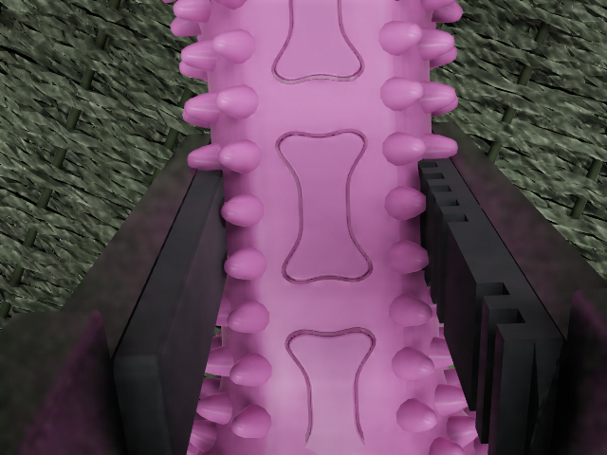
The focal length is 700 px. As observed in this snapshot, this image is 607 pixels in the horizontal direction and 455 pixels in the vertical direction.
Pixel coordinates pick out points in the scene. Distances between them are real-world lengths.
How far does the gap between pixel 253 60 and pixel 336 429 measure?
0.043 meters

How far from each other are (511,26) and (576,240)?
5.3 centimetres

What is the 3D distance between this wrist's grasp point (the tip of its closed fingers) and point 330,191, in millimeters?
20

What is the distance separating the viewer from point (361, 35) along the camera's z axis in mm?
77

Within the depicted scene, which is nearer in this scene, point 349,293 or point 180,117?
point 349,293

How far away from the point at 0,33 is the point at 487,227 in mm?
143

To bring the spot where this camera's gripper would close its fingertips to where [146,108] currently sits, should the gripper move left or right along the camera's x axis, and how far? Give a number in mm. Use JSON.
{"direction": "left", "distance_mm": 40}

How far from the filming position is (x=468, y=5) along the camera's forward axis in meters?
0.161

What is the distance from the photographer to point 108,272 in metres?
0.058

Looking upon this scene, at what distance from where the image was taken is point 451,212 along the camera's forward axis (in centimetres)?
6.6

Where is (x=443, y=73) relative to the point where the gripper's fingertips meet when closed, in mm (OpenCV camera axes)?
(31, -29, 67)

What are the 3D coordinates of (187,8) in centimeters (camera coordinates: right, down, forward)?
(-1.3, -2.5, 8.0)

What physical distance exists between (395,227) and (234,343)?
0.024 meters

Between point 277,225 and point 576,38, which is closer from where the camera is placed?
point 277,225

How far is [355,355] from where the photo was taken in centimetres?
7.9

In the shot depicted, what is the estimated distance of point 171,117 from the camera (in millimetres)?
165

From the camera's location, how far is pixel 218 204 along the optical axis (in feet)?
0.255

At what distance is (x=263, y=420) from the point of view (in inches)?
3.12

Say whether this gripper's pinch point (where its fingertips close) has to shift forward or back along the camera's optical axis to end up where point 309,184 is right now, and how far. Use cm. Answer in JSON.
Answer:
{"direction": "back", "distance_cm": 2.0}

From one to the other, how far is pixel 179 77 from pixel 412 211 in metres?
0.103

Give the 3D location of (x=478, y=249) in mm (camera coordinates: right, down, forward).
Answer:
(15, 2, 58)

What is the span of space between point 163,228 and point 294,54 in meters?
0.025

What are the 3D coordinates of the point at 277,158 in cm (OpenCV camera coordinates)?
(-0.3, -0.8, 7.8)

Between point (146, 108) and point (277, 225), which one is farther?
point (146, 108)

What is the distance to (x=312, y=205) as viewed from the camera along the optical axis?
0.078 metres
